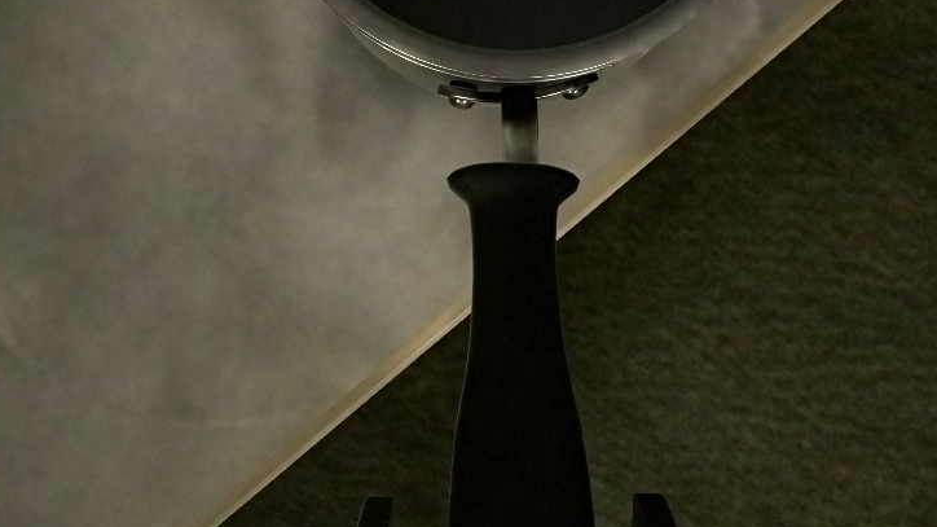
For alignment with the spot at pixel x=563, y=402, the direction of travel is right.
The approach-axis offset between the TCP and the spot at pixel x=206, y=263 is 10 centimeters.
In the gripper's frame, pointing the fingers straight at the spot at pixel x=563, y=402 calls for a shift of 1 centimeter to the right and 3 centimeters up.
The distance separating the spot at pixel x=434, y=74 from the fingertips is 13 centimeters.
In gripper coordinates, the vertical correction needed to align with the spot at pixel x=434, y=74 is 11 centimeters up.
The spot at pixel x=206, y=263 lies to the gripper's left.
